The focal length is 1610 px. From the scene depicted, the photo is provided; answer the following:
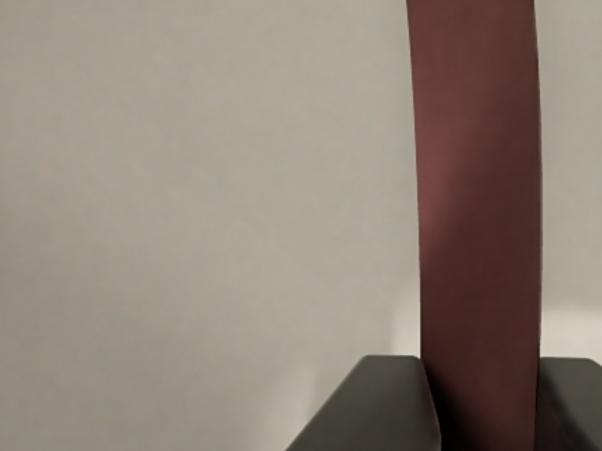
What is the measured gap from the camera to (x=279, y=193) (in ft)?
0.541

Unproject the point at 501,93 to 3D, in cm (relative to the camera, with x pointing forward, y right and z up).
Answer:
(9.8, 1.2, 0.8)

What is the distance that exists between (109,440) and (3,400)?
12mm

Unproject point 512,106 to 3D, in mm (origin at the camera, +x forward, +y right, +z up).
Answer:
(98, 13, 7)

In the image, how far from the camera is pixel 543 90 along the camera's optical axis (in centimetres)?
16.1

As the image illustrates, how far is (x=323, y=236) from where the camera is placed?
0.167 metres

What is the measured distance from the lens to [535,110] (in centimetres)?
9.8

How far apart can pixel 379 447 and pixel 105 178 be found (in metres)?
0.079

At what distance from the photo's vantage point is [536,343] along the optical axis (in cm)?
10.4

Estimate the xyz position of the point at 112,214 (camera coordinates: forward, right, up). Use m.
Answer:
(0.166, -0.019, 0.001)

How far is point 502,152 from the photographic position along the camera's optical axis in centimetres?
10.0

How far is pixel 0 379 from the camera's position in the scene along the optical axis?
173mm

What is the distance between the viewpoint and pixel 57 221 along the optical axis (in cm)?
16.6

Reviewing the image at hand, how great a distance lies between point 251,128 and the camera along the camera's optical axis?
6.39 inches
